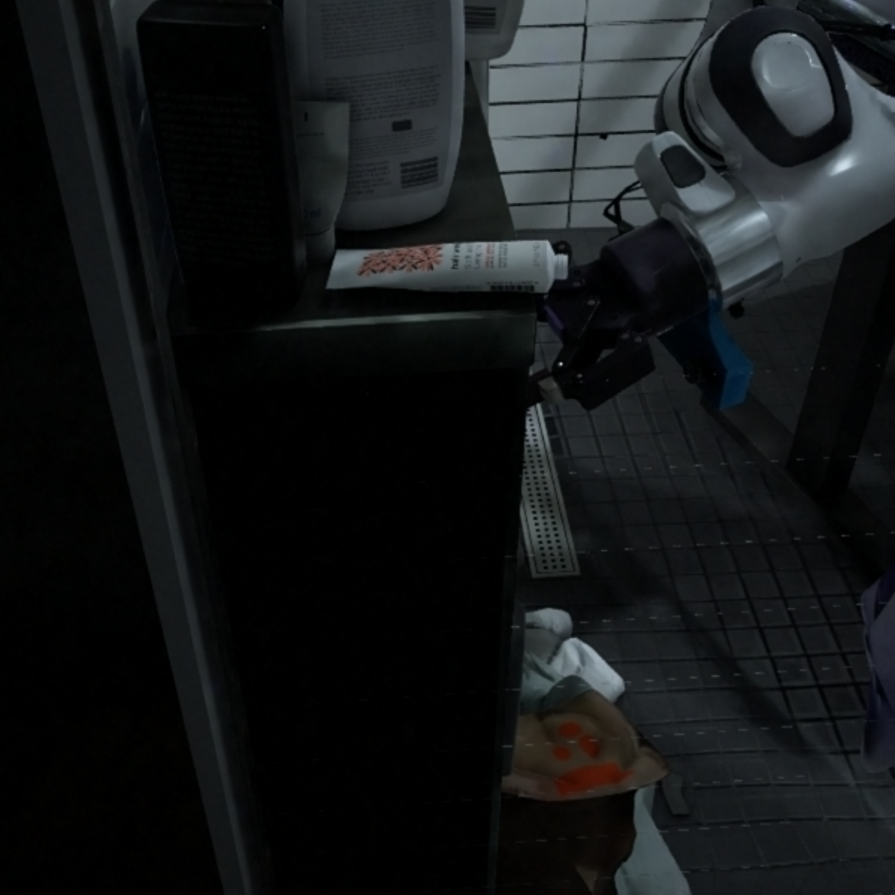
Edge to edge, how wide is the black container near (248, 165)? Answer in a sentence.
That'd be about 7.3 cm.
Next: overall length of the black container near (248, 165). Tell me briefly.
Roughly 16.6 cm at its longest.
distance camera the white tube near (496, 266)
Tell me briefly.
Roughly 66.0 cm from the viewpoint.
Tell me the distance from the camera to the black container near (248, 165). Tell me briefly.
Maybe 61.1 cm.
